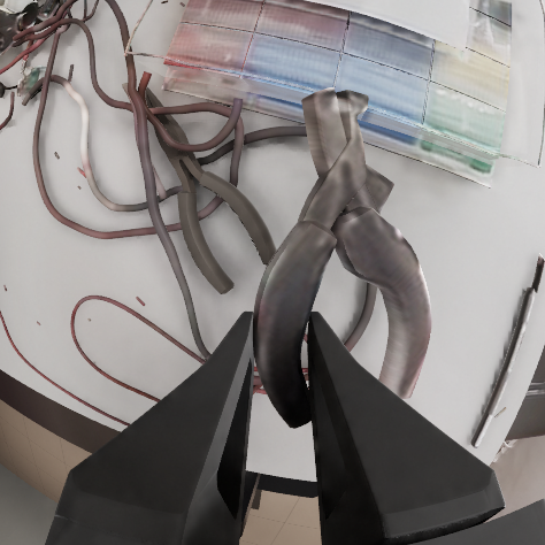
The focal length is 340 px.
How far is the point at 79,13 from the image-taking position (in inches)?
6.76

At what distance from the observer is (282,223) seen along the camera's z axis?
188 millimetres

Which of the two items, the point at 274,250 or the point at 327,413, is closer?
the point at 327,413

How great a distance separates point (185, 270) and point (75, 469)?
0.565 feet

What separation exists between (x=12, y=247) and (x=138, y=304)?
0.466 ft

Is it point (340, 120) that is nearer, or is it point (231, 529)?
point (231, 529)

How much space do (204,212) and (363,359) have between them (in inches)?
5.17

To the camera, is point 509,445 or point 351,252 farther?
point 509,445

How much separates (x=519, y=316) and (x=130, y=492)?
221mm

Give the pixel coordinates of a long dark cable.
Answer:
(133,96)

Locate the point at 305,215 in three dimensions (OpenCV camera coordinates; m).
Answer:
(0.010, -0.016, 0.097)

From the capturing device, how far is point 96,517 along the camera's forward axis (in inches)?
1.27

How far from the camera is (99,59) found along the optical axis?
0.589 ft

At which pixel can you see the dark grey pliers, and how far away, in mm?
(374,259), 98 mm

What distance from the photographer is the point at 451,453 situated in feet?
0.139

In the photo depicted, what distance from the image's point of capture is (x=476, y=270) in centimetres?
17.5

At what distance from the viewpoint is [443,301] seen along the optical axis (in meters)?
0.184

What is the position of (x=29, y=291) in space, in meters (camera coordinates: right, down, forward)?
(-0.210, 0.025, 0.242)

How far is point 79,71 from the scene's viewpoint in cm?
18.4
